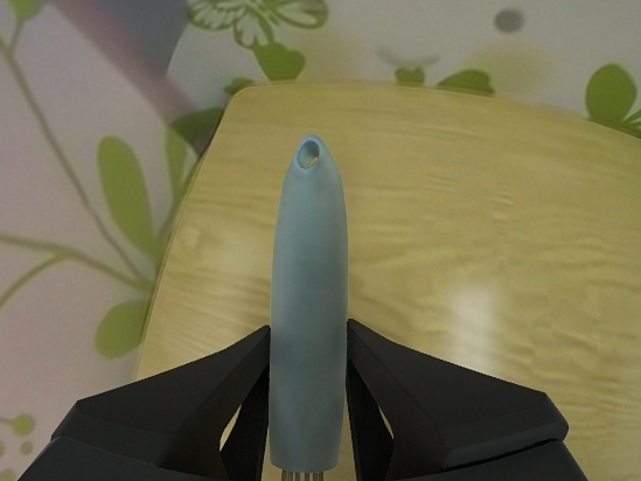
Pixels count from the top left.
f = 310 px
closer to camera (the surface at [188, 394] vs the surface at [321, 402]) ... surface at [188, 394]
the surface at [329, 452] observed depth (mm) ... 77
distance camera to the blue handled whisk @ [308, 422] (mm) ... 79
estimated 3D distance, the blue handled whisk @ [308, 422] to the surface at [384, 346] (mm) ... 36
